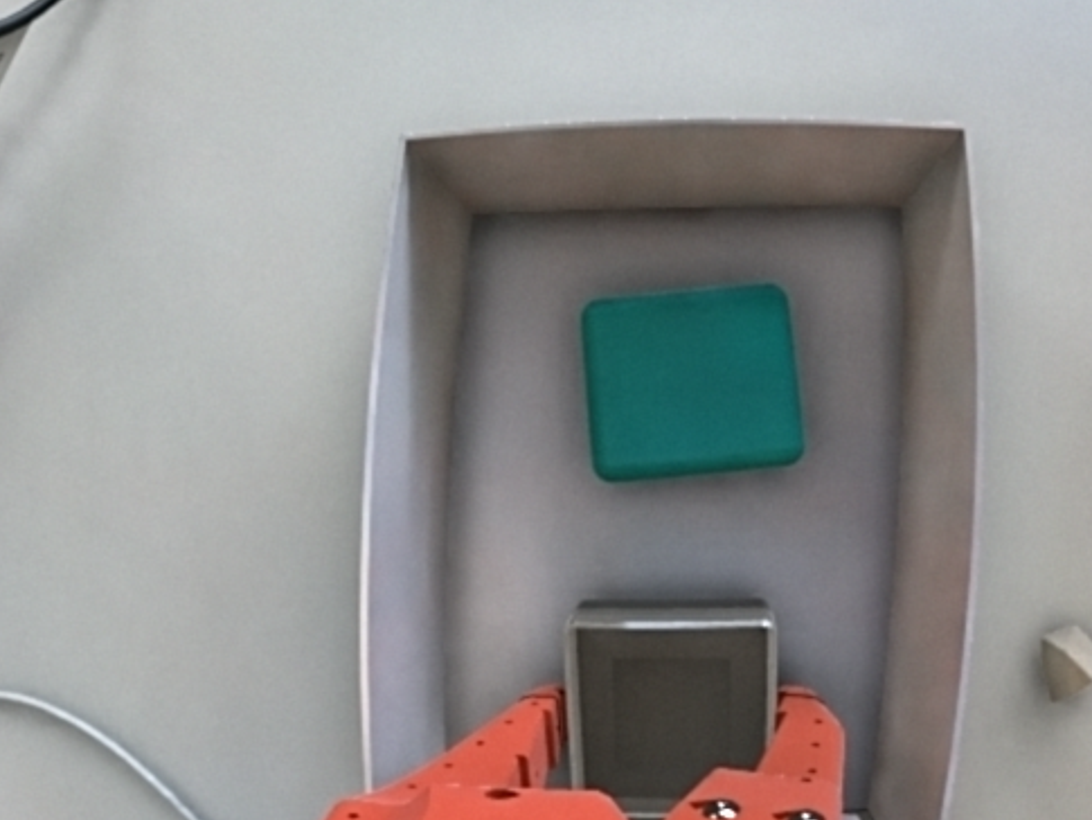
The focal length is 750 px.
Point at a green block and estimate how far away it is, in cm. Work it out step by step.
Location: (737, 384)
Edges: (585, 393), (796, 372)
Span in the image = √((796 - 585)² + (393 - 372)²) = 212 px
Real span ≈ 4.7 cm
Depth = focal length × real span / span in the image = 750 × 4.7 / 212 = 16.6 cm
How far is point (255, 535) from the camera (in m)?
0.18
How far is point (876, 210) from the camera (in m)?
0.18
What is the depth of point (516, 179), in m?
0.16
